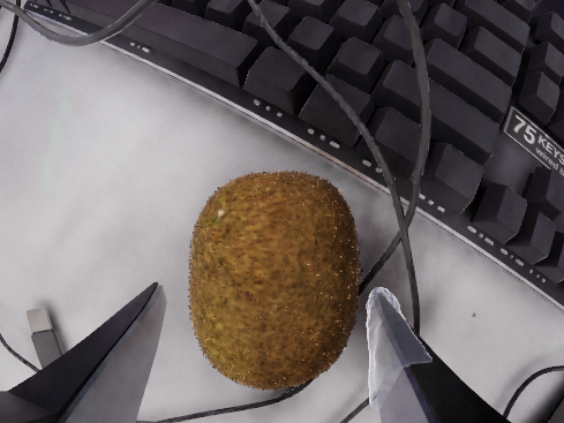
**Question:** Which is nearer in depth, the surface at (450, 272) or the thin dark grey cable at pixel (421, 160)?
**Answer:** The thin dark grey cable at pixel (421, 160) is nearer.

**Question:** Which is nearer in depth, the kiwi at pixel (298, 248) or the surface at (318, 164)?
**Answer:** The kiwi at pixel (298, 248) is nearer.

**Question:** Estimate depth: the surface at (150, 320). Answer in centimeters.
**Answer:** Maybe 8.7 centimeters.

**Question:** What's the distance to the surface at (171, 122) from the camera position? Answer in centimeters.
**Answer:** That's 13.7 centimeters.

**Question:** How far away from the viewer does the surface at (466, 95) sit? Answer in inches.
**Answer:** 3.8 inches or so.

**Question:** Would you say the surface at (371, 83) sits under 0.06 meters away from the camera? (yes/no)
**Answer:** no

